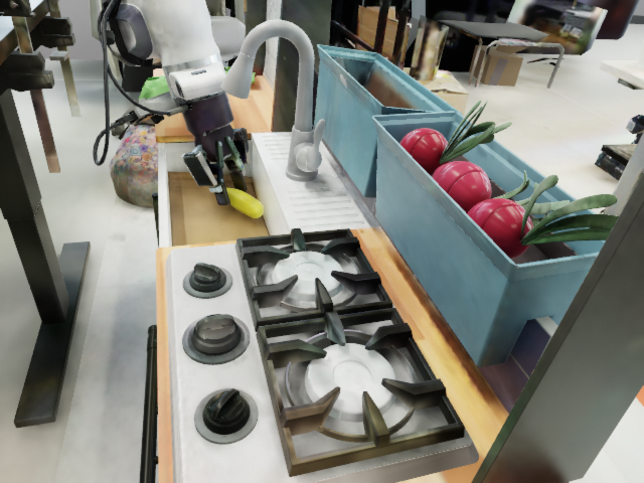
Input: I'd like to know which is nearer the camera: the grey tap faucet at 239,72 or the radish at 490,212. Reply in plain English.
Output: The radish.
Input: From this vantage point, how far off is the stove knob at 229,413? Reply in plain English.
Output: That's 355 mm.
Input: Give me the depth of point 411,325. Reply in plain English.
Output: The camera is 486 mm from point 411,325.
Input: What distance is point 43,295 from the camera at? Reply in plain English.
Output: Estimated at 1110 mm.
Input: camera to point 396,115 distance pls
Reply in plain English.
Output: Around 515 mm.
